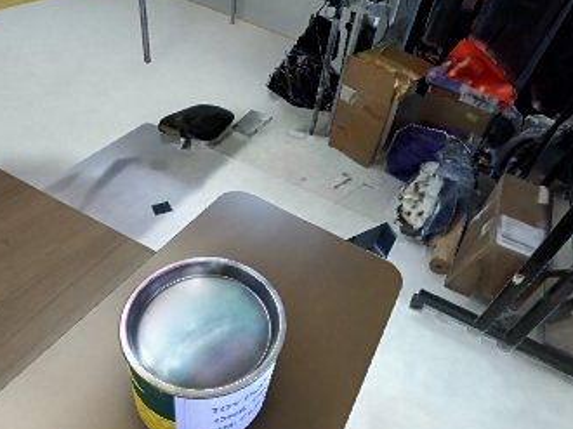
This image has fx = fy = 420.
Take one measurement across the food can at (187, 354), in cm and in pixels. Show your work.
True span: about 6.1 cm
Endpoints: (128, 371), (286, 328)
Span in pixels = sqrt((286 - 128)^2 + (371 - 328)^2) = 164 px
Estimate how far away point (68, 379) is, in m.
0.197
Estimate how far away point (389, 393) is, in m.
1.122
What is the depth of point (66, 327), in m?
0.350
